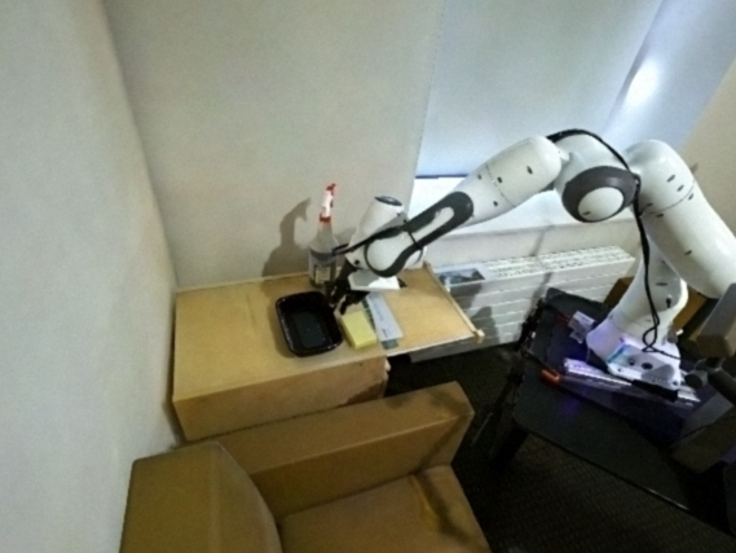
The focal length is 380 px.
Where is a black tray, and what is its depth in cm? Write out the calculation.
Location: (298, 321)
Edges: (282, 332), (334, 314)
Size in pixels = sqrt((334 - 282)^2 + (332 - 314)^2) = 55 px
True size: about 15.2 cm
Distance from the camera = focal length * true size / size in pixels = 380 * 15.2 / 55 = 105.0 cm
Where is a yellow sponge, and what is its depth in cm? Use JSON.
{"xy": [362, 332], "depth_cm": 104.9}
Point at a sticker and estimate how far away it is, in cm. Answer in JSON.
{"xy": [468, 276], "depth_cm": 154.2}
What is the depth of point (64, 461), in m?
0.426
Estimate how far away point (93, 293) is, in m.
0.561
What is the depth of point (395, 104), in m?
1.105
